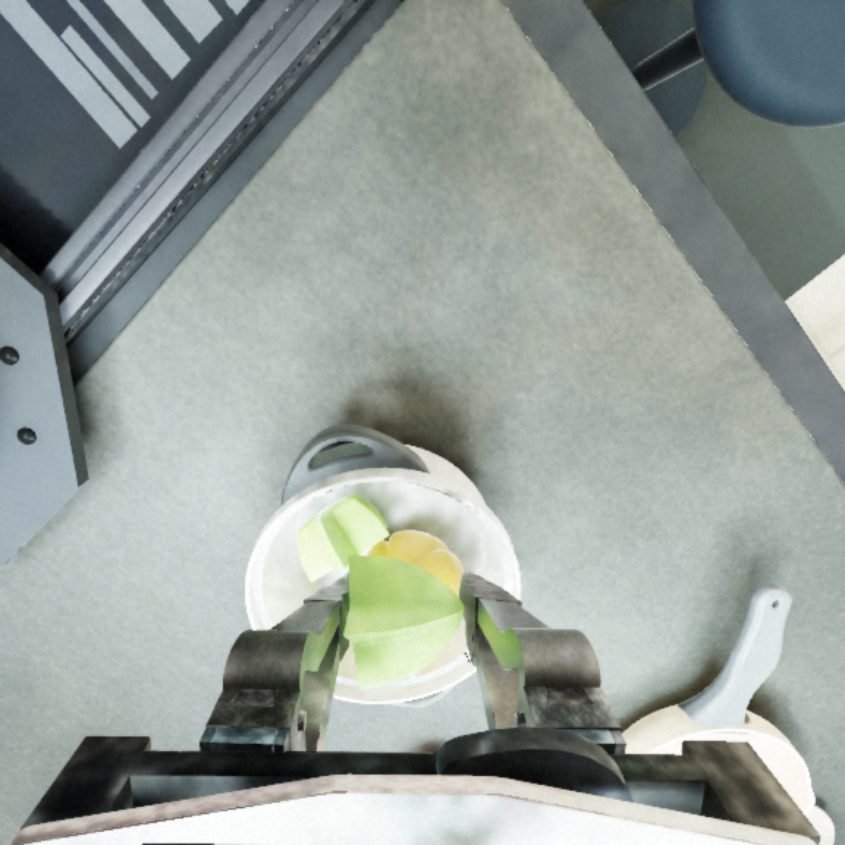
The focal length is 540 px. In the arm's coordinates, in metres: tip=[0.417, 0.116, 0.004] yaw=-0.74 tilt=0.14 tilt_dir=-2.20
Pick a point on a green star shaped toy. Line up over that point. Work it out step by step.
Green star shaped toy: at (317, 544)
Spot straight below the gripper: (402, 504)
Offset right in the image ≈ -0.041 m
Offset up in the image ≈ -0.007 m
Image right, in the arm's axes = (cos(yaw), sin(yaw)) = (cos(-0.74), sin(-0.74)) = (0.738, -0.674)
Image up, in the arm's axes = (-sin(yaw), cos(yaw)) = (0.674, 0.738)
Move = offset right · image right + offset up · image up = -0.041 · (0.738, -0.674) + (-0.007) · (0.674, 0.738) = (-0.035, 0.022) m
New position = tip + move = (0.417, 0.116) + (-0.035, 0.022) = (0.382, 0.138) m
Distance to move = √((-0.035)² + 0.022²) = 0.041 m
Lined up before the move (within 0.02 m)? 0.041 ≥ 0.02, so no
